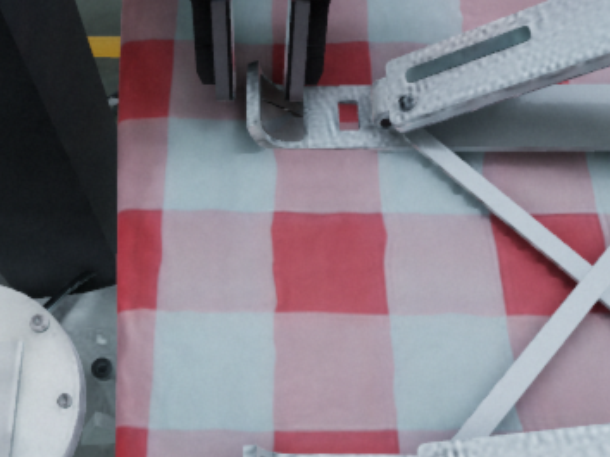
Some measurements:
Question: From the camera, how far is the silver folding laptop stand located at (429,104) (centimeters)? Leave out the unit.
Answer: 26.8

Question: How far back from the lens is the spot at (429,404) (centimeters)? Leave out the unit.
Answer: 23.9

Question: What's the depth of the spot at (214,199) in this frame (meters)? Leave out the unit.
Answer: 0.269

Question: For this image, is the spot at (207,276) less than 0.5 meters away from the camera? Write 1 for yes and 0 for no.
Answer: 1

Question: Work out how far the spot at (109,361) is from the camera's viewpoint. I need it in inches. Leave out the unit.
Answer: 30.5

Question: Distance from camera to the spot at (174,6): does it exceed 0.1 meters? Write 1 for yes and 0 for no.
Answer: 1

